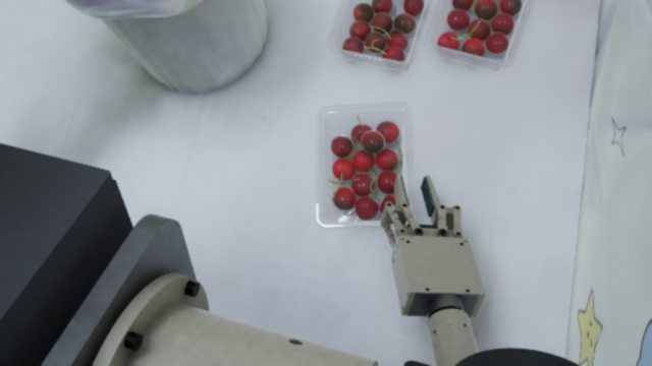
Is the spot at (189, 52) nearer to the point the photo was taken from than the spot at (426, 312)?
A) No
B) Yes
A
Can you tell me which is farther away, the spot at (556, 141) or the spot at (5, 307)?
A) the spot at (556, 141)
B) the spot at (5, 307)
A
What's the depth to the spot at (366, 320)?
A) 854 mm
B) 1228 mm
A
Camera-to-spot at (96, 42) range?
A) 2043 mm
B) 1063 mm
B
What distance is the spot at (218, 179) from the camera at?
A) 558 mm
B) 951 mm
B
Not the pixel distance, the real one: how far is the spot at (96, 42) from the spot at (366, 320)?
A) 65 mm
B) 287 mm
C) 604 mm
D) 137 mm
C
